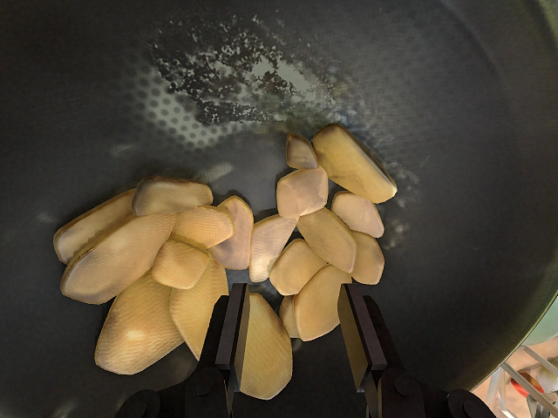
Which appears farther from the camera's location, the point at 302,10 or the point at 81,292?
the point at 81,292

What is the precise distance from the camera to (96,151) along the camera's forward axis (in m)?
0.12

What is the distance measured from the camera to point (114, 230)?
136mm

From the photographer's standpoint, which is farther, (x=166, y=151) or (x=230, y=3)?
(x=166, y=151)

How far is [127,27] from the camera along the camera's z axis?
9.2 cm

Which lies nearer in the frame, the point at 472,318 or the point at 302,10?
the point at 302,10

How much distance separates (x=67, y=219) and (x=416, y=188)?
212mm

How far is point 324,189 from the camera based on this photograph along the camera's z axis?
0.17m

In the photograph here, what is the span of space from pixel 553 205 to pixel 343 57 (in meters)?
0.13

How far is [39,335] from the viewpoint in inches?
5.31

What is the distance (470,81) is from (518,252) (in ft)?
0.35

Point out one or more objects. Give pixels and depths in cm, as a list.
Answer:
- potato slice [309,185]: 17.2 cm

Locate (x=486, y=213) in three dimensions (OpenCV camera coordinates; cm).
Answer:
(12.8, 0.3, 14.9)

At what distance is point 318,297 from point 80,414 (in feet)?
0.56

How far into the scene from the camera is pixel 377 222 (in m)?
0.18

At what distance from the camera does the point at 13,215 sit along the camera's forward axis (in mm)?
113

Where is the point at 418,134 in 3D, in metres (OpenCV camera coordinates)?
(0.082, -0.044, 0.143)

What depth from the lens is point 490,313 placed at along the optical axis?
0.16 m
